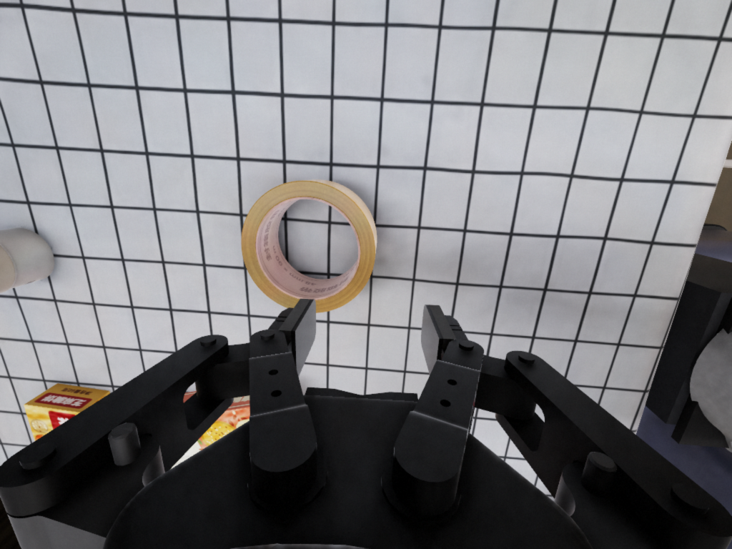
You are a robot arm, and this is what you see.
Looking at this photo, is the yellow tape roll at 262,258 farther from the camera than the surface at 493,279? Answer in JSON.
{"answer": false}
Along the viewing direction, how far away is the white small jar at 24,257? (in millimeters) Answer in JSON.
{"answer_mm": 268}
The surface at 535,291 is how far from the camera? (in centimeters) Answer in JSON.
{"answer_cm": 27.6}
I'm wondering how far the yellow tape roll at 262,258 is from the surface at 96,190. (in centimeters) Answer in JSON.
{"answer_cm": 17.0}
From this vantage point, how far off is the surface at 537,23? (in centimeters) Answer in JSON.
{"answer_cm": 21.8}
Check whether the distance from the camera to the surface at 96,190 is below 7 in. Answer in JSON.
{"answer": false}
